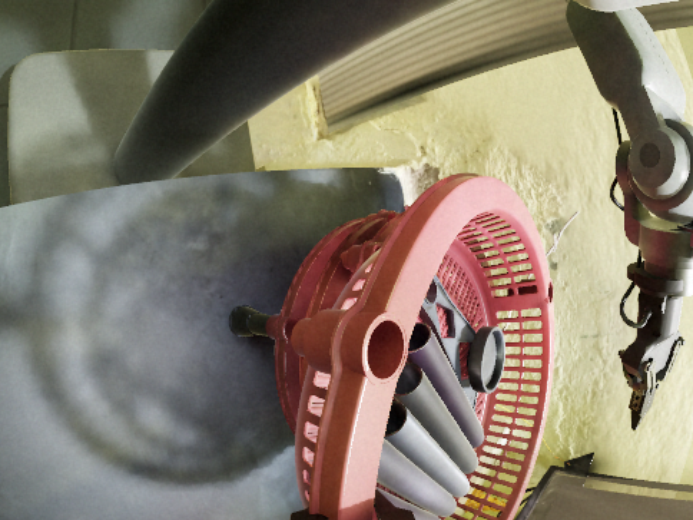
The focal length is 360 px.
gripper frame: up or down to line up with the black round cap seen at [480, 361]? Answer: Shift up.
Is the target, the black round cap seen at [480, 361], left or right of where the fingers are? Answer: Right, as far as I can tell.
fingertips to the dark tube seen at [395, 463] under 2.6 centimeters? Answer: No.
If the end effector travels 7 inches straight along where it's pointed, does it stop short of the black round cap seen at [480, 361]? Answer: No.
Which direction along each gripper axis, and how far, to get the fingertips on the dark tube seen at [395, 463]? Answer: Move 2.9 centimeters to the right, 1.1 centimeters down and 4.6 centimeters forward.
